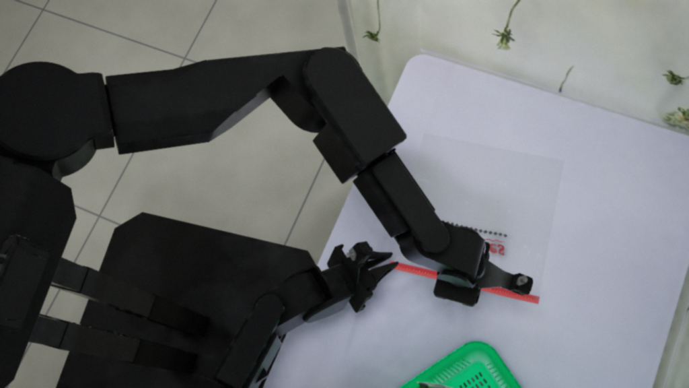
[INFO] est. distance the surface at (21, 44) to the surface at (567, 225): 204 centimeters.
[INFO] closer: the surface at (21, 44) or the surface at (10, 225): The surface at (10, 225).
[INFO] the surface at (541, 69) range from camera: 125 centimeters.
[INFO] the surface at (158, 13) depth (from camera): 235 centimeters.
